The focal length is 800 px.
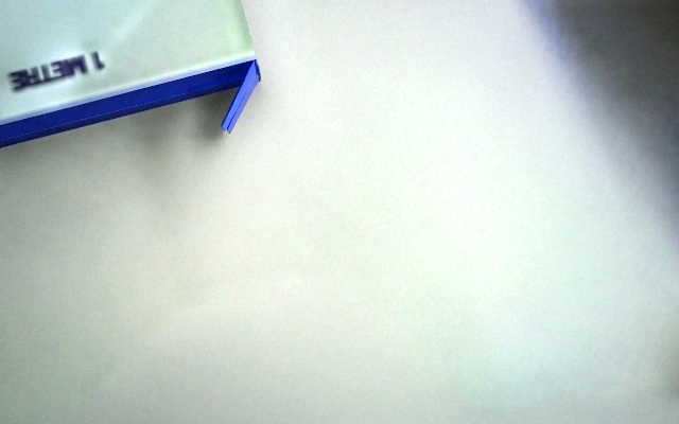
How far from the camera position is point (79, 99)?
20.3cm

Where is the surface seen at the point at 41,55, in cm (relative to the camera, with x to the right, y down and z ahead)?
(-7.5, -4.0, 20.2)

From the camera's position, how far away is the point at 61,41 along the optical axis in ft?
0.67

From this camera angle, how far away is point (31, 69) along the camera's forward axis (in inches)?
7.95

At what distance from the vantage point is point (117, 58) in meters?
0.20

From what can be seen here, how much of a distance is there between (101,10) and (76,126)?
47 mm

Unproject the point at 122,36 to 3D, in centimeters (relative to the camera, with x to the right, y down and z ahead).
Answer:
(-5.5, -4.5, 20.4)

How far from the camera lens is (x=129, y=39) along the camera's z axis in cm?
20.4

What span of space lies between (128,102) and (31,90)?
25 mm

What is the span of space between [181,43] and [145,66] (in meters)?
0.01

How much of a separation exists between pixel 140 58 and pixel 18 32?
0.03 meters

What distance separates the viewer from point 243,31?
20.6cm

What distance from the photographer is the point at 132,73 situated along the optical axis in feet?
0.67

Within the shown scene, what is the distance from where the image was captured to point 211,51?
0.20 meters

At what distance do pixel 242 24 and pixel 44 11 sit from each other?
50 millimetres

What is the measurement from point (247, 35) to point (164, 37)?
2.1 cm

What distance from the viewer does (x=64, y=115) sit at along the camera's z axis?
21.0cm

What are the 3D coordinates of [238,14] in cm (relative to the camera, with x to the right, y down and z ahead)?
(-2.6, -5.1, 20.6)
